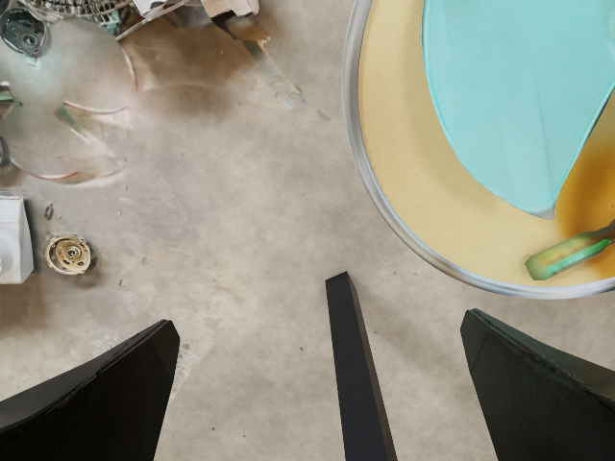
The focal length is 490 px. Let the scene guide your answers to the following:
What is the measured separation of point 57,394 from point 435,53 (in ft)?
1.036

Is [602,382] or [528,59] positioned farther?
[528,59]

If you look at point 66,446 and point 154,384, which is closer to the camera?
point 66,446

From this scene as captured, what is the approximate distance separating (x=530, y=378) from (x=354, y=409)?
599 mm

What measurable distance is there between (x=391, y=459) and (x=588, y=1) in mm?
508

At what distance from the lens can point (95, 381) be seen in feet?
0.327

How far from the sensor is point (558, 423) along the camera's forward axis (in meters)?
0.091

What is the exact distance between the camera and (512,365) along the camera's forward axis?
110mm

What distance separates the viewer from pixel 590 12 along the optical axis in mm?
325

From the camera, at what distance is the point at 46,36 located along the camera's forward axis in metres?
0.876

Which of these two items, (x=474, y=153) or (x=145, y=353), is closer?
(x=145, y=353)

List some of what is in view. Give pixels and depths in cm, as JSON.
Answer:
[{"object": "cream motor end cap", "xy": [73, 256], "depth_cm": 101.4}, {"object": "green handled screwdriver", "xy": [592, 244], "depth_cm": 40.5}, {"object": "black hub", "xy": [18, 26], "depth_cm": 85.7}]

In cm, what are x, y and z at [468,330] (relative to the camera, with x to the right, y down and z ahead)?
(4.7, 2.9, 14.1)

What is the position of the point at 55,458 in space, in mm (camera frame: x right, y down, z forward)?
(-45, 40, 86)

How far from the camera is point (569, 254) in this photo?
408 millimetres

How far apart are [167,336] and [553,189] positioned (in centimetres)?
29.1

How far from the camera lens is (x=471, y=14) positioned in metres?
0.331

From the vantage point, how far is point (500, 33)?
0.329m
